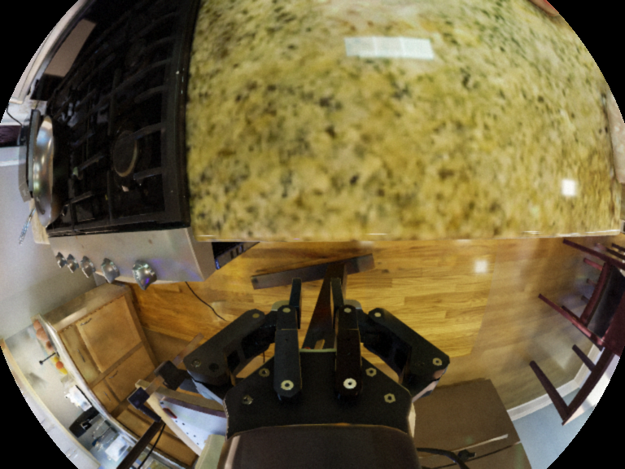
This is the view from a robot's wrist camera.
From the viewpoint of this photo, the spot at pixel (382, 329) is 12 cm away.
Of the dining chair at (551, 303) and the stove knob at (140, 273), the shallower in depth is the stove knob.
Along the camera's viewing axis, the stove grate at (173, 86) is 21 cm out.
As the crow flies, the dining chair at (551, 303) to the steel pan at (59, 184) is 224 cm.
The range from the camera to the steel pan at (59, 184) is 25 cm.
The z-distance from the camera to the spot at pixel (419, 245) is 110 cm.
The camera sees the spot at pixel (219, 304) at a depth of 140 cm.
